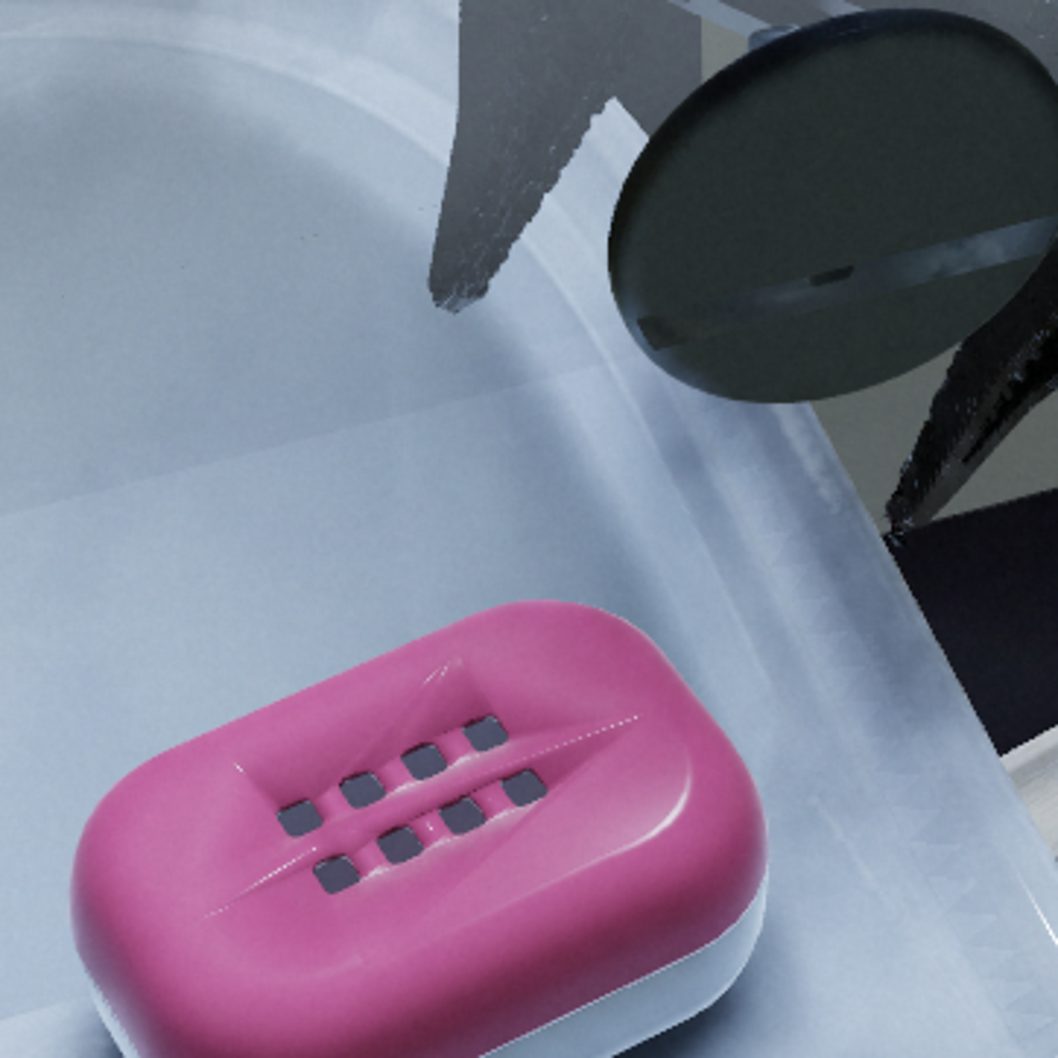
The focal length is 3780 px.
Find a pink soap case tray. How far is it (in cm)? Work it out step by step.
Position in the image: (659, 869)
Edge pixels: (109, 1008), (709, 716)
Size in the image = sqrt((709 - 109)^2 + (1008 - 716)^2) = 667 px
Physical size ≈ 11.4 cm
Depth = focal length * physical size / size in the image = 3780 * 11.4 / 667 = 64.6 cm
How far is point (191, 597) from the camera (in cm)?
85.5
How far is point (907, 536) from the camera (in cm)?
112.7
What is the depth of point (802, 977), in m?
0.682
